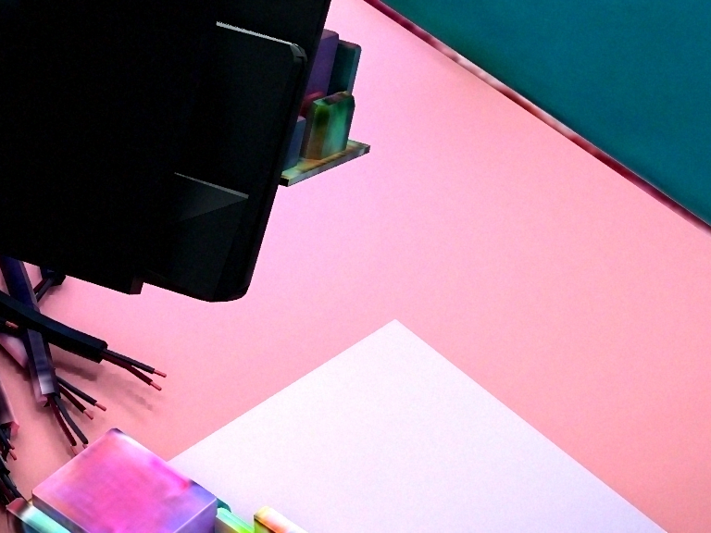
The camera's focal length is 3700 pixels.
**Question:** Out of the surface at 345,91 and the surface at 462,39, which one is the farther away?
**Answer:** the surface at 462,39

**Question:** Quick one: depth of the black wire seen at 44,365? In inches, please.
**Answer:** 43.1 in

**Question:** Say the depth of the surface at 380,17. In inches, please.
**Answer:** 48.2 in

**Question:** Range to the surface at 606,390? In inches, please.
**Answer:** 43.3 in

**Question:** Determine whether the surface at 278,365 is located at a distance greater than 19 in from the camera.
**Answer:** yes

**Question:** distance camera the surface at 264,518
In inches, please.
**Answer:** 40.4 in

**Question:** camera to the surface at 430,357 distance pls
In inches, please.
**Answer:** 43.6 in

